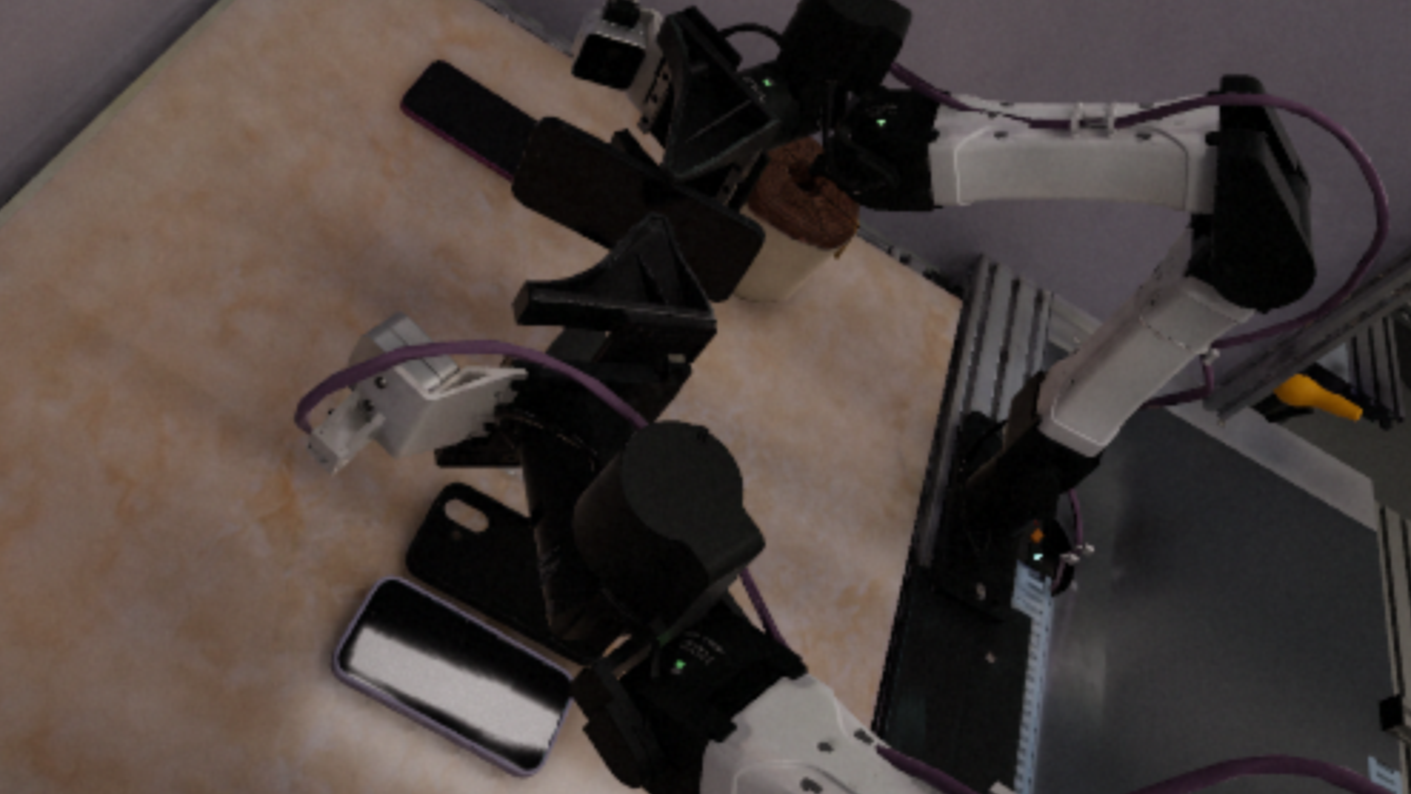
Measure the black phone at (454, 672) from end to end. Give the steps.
True size ≈ 14.5 cm
Opposite edges: (358, 620), (556, 727)
Size in pixels = sqrt((556 - 358)^2 + (727 - 620)^2) = 225 px
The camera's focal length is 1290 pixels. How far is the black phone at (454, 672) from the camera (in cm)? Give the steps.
Distance from the camera = focal length * true size / size in pixels = 1290 * 14.5 / 225 = 83.1 cm
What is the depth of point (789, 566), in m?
1.01
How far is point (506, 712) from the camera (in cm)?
82.6
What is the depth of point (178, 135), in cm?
96.1
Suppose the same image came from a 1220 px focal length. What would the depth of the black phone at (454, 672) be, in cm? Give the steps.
Distance from the camera = focal length * true size / size in pixels = 1220 * 14.5 / 225 = 78.6 cm
